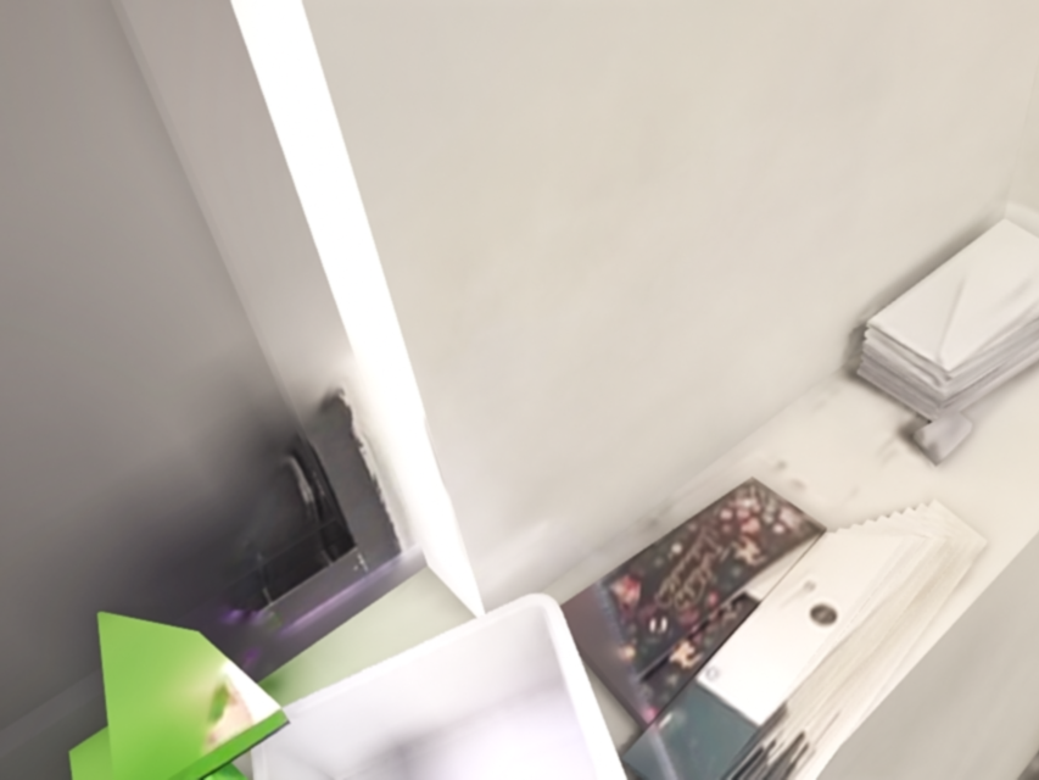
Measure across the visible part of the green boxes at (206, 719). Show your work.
Actual size ≈ 12.1 cm
Edge pixels: (106, 699), (274, 733)
Size in the image = √((274 - 106)² + (733 - 699)²) = 171 px
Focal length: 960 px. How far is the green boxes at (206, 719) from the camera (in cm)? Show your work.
Depth = focal length × actual size / size in the image = 960 × 12.1 / 171 = 67.9 cm
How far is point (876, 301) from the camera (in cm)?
102.7
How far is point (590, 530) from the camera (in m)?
0.86
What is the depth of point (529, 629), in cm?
70.5
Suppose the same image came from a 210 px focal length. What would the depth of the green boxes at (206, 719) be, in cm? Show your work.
Depth = focal length × actual size / size in the image = 210 × 12.1 / 171 = 14.9 cm
